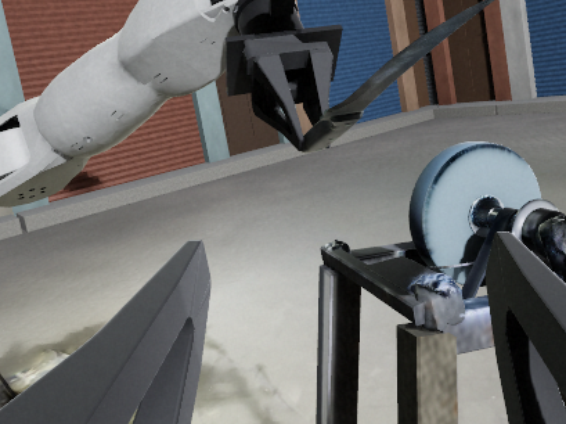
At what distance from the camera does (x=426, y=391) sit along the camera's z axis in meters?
0.32

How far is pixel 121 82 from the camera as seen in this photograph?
0.61 metres

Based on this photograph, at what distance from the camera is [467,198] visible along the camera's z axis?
0.43 metres

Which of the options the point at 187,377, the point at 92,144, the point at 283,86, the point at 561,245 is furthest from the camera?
the point at 92,144

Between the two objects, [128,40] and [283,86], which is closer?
[283,86]

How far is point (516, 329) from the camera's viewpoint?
10.3 centimetres

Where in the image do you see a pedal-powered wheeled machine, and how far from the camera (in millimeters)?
(480, 197), 428 millimeters

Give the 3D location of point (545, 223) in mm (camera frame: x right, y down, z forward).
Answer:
(170, 8, 349)

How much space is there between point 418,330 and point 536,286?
0.810 ft

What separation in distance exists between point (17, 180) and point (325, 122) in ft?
1.64

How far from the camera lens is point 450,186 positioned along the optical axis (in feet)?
1.38

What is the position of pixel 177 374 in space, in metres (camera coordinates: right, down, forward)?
(-0.019, 0.029, 0.110)

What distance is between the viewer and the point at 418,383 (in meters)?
0.32

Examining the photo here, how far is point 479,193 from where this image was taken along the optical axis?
16.90 inches

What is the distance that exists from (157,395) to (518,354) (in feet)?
0.22

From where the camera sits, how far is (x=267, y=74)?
0.44 metres

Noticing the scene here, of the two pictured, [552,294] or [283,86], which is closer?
[552,294]

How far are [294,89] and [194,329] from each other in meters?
0.40
